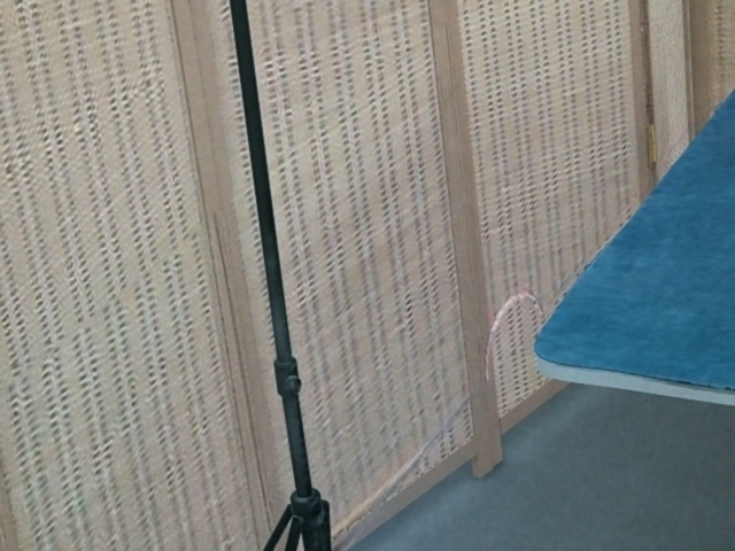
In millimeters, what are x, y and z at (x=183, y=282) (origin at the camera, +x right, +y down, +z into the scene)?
(-251, 10, 3260)

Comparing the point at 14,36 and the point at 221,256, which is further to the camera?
the point at 221,256

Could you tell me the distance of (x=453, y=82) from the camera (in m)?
3.62

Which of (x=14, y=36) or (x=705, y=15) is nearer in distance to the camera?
(x=14, y=36)

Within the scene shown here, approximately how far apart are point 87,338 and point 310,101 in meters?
0.51

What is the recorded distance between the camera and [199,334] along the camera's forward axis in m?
3.31

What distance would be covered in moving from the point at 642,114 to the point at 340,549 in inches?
36.75

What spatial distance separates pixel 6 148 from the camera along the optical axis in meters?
2.92

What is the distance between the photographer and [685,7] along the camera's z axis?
14.596 ft

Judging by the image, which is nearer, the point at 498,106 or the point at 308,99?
the point at 308,99

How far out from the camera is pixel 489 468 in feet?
12.84

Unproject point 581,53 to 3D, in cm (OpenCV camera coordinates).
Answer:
(34.5, -35.8, 386.0)

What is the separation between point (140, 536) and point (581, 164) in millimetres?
1068

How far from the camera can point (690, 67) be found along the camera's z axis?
14.810 ft

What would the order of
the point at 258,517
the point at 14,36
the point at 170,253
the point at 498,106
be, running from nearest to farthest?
the point at 14,36 < the point at 170,253 < the point at 258,517 < the point at 498,106

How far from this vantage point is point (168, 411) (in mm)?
3286

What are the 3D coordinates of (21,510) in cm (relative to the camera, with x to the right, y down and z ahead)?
(-44.4, 30.1, 307.8)

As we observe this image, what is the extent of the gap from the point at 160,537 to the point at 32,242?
1.776 ft

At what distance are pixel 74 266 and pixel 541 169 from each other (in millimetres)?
1030

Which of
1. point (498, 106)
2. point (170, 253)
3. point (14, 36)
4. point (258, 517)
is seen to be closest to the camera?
point (14, 36)

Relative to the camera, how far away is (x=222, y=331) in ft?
10.99

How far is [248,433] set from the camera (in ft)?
11.28

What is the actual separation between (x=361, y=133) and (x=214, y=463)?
0.52 meters
